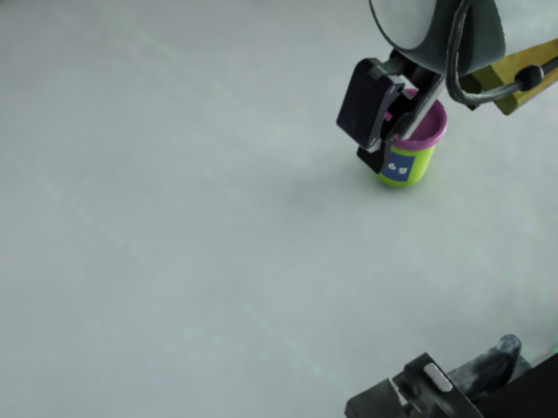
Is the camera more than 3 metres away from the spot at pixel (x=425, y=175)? No.
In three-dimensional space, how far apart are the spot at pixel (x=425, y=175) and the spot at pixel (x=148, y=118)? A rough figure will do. 0.2 metres.
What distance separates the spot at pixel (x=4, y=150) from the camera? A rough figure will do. 1.7 metres.
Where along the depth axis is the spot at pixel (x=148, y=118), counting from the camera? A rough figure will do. 1.7 metres.
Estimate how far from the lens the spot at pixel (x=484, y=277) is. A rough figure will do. 1.7 metres.
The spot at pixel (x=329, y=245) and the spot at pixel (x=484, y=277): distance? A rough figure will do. 0.1 metres.
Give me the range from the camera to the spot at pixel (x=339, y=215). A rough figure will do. 1.7 metres.
